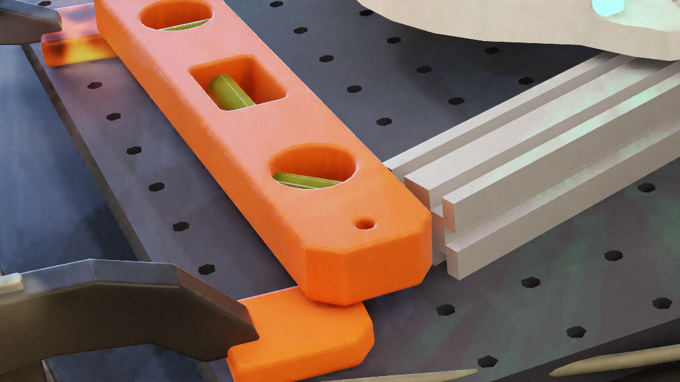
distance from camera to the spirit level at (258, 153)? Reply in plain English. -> Maybe 0.466 m.
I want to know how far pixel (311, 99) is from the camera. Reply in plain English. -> Roughly 0.493 m from the viewpoint.
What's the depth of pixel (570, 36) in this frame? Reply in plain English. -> Depth: 0.498 m.
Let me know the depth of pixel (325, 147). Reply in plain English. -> 0.469 m or so.
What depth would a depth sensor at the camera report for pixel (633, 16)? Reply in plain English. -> Estimated at 0.489 m.
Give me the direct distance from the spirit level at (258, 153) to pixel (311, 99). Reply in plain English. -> The distance is about 0.035 m.
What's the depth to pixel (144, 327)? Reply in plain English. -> I'd estimate 0.411 m.
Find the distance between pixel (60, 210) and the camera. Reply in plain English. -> Depth: 0.529 m.
